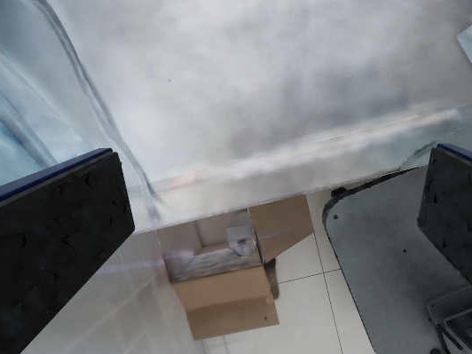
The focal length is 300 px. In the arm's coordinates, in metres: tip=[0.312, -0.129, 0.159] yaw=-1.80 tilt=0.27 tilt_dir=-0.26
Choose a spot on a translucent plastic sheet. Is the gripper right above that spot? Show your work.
Translucent plastic sheet: at (94, 100)
Going straight down, the gripper lands at: (277, 172)
Offset right in the image ≈ -0.131 m
Offset up in the image ≈ 0.053 m
Image right, in the arm's axes = (cos(yaw), sin(yaw)) = (cos(-1.80), sin(-1.80)) = (-0.227, -0.974)
Image up, in the arm's axes = (-sin(yaw), cos(yaw)) = (0.974, -0.227)
Move = offset right × image right + offset up × image up = -0.131 × (-0.227, -0.974) + 0.053 × (0.974, -0.227) = (0.081, 0.116) m
Goal = tip + move = (0.312, -0.129) + (0.081, 0.116) = (0.393, -0.013) m
Distance to move = √(0.081² + 0.116²) = 0.141 m
Lined up (within 0.02 m)? 0.141 ≥ 0.02, so no
